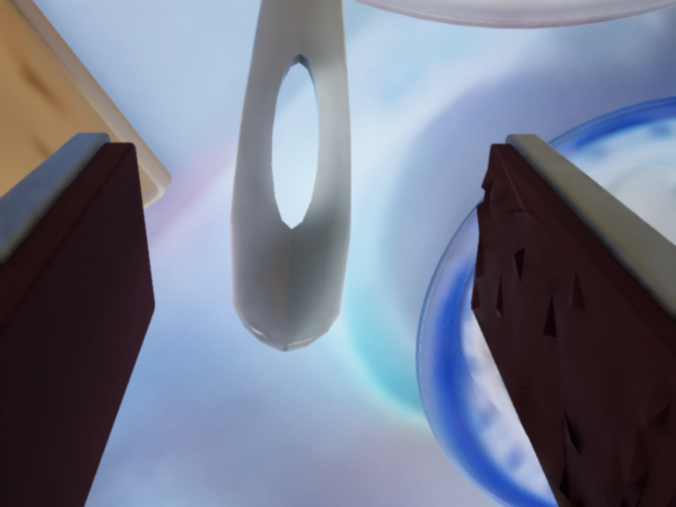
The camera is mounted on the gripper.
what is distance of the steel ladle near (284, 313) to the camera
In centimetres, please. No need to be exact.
8 cm
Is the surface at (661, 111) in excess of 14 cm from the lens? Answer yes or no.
yes
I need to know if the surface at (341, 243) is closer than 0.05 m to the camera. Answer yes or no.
no
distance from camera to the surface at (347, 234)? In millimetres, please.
86 mm
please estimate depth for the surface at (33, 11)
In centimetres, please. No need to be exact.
23 cm
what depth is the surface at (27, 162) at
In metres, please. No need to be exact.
0.24 m
